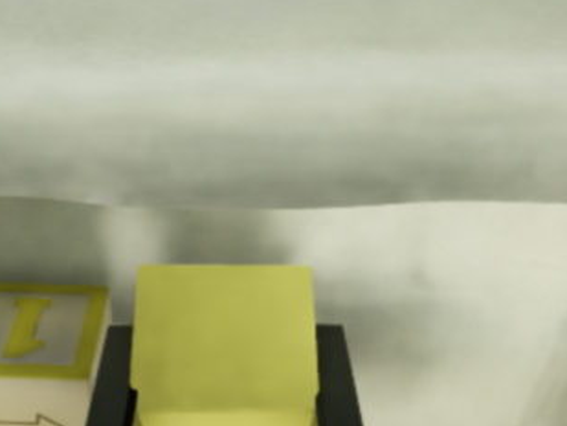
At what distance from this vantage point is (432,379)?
0.180 m

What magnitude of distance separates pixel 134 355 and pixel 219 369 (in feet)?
0.044

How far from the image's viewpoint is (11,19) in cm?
7.1

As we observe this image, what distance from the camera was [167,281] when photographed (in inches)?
4.91

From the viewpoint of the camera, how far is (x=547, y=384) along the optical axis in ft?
0.590

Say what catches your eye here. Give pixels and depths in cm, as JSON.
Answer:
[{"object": "yellow block", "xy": [241, 351], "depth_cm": 11.8}]

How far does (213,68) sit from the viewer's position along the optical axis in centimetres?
6.3

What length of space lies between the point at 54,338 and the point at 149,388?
0.040 m

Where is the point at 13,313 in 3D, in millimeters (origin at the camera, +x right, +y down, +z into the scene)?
(-55, 20, 151)

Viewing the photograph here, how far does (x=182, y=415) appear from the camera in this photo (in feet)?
0.372

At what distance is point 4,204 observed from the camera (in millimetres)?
151

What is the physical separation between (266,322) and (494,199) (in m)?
0.064

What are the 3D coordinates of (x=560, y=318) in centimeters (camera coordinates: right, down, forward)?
(6.0, 2.3, 17.0)

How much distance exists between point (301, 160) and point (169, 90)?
11 millimetres

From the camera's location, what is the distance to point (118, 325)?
0.126 m
